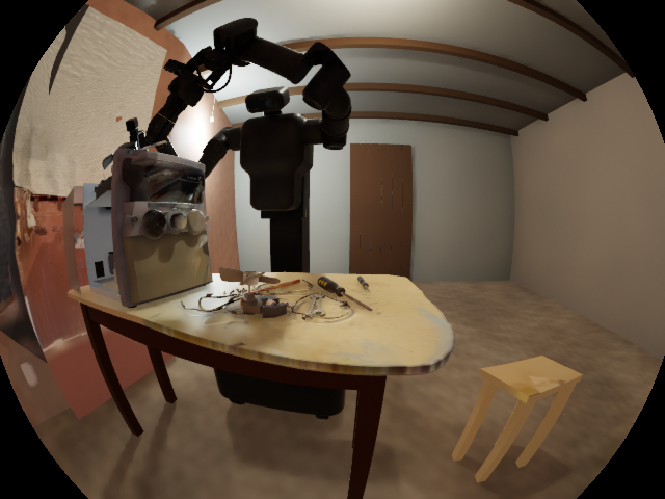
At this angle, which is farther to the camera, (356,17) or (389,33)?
(389,33)

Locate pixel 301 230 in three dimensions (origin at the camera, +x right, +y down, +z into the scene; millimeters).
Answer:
(-133, -83, 1031)

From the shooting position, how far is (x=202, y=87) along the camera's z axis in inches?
16.90

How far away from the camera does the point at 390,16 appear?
1098 millimetres

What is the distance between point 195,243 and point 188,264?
0.057 metres

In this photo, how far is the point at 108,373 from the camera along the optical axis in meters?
0.508

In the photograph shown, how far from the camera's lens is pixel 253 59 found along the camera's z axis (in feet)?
1.415

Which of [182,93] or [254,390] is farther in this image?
[254,390]

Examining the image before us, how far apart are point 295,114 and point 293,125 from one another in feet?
0.148

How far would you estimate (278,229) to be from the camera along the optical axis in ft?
3.384

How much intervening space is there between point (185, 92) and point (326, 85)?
336 mm

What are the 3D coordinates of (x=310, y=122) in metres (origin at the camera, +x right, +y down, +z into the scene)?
(-0.079, -0.450, 0.766)

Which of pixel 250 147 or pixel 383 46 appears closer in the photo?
pixel 250 147

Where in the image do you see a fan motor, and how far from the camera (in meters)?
[250,301], 0.399 meters

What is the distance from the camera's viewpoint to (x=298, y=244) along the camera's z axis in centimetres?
103.0

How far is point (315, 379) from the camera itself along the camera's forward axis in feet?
1.259

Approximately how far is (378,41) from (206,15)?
1329 millimetres

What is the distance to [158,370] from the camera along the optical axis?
78.4 cm
